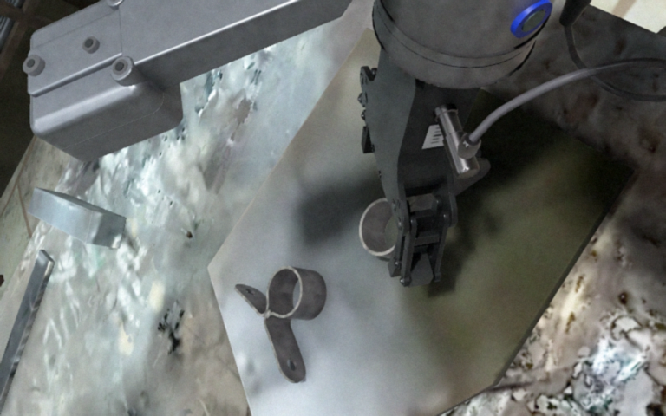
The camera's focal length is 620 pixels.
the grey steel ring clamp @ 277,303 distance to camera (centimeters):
45.2
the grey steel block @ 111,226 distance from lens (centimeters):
66.4
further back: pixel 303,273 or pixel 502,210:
pixel 303,273
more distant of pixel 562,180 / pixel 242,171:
pixel 242,171
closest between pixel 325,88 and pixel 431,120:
pixel 431,120
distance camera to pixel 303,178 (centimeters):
48.5
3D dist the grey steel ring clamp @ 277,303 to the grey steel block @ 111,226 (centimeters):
29.4
